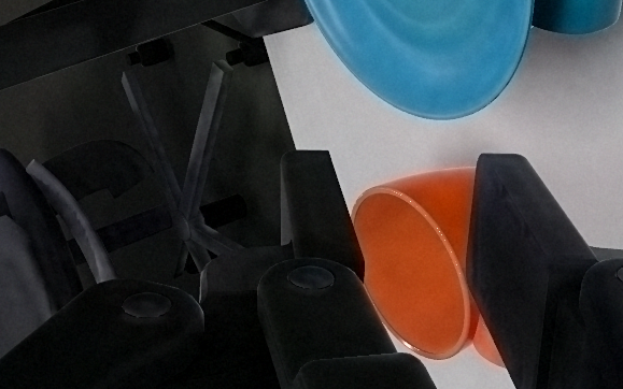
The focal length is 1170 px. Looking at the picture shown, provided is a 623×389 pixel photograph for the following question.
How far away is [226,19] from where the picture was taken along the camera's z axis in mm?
1900

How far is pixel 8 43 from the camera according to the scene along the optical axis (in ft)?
1.296

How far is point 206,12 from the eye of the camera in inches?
17.15

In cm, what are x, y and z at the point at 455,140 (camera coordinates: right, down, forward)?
(4.9, -1.8, 40.1)

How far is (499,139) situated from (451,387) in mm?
120

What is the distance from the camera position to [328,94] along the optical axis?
0.458 m

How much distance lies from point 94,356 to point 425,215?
0.808 ft

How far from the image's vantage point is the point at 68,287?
1.708 meters

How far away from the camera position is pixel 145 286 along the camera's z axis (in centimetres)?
12.5

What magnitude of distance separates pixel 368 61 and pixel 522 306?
0.198 meters

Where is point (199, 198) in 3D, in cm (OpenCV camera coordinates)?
(-18.2, 0.6, 190.2)

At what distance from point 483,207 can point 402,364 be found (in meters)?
0.069

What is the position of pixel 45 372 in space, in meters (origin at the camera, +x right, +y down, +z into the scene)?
(-0.025, 0.017, 0.109)

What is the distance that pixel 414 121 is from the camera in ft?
1.368

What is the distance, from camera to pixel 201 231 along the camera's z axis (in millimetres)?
1902

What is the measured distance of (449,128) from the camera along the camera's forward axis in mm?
402
